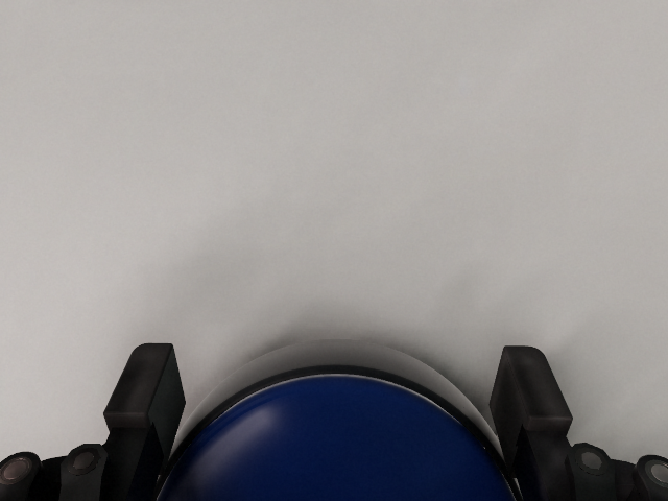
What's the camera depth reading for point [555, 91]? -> 0.147 m
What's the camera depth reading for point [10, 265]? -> 0.141 m
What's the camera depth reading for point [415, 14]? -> 0.151 m
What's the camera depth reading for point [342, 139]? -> 0.146 m
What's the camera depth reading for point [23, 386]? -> 0.137 m
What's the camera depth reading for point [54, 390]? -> 0.137 m
